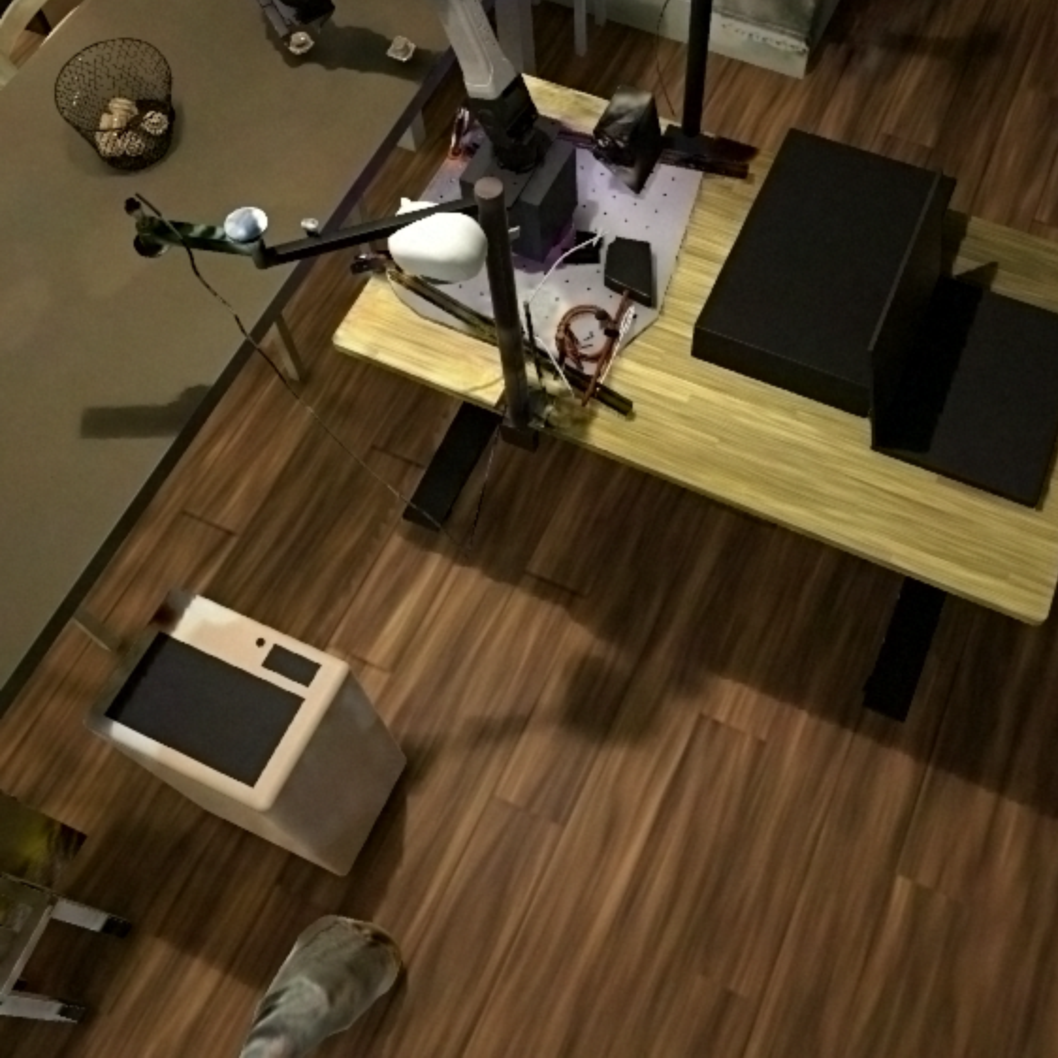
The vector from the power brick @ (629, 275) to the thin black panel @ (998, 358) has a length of 0.6 m.
